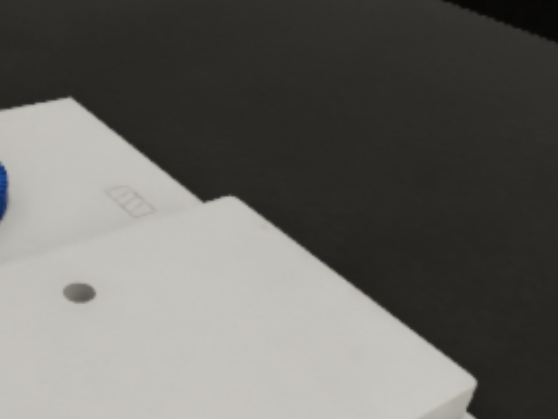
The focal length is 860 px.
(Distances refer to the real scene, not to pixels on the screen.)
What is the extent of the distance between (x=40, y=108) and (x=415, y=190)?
16.1 cm

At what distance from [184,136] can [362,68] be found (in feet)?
0.462

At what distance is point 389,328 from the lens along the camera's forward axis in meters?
0.251

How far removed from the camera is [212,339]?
0.232 meters

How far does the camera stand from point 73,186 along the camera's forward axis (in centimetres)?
31.0

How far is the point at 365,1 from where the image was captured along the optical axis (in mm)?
579

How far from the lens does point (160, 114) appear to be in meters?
0.386

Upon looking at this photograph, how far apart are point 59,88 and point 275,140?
10.3cm

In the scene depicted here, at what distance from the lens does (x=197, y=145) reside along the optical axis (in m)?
0.368

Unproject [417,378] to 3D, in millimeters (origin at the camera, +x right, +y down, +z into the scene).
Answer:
(36, 45, 235)

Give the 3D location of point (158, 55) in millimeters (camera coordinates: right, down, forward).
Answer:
(-63, -79, 443)

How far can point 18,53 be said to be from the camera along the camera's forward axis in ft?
1.366

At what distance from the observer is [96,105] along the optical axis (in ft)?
1.255

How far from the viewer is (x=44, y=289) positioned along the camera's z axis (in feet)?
0.774

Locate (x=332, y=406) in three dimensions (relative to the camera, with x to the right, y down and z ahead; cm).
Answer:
(1.3, 4.9, 21.9)
